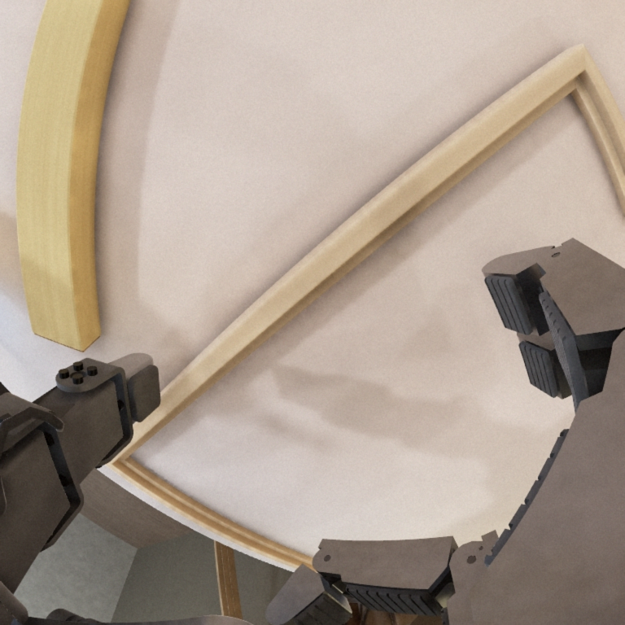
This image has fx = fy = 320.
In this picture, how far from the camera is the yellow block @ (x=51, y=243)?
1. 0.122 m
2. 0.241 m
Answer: 1
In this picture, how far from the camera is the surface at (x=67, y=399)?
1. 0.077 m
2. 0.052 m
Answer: 1
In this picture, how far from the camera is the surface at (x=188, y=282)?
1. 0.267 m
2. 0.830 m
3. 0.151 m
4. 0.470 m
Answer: 3
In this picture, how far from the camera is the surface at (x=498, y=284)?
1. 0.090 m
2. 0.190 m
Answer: 1
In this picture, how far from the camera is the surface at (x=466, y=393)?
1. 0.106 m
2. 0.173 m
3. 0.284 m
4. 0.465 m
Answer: 2
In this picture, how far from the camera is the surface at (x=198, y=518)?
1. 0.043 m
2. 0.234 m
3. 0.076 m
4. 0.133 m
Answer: 2
